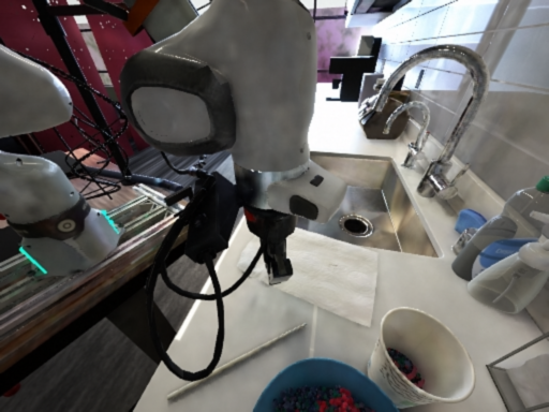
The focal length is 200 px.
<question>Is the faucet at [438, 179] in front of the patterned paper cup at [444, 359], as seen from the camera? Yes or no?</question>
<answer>No.</answer>
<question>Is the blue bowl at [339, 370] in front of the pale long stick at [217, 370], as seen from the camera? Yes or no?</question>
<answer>Yes.</answer>
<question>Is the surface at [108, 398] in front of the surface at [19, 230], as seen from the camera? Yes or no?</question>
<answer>No.</answer>
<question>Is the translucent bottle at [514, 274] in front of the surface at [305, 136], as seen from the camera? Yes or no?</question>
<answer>No.</answer>
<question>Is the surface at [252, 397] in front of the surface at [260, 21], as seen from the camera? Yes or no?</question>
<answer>No.</answer>
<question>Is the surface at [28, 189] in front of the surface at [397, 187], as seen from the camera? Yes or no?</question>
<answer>Yes.</answer>
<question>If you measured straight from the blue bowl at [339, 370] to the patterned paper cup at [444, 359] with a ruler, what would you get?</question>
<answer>About 12.3 cm.</answer>
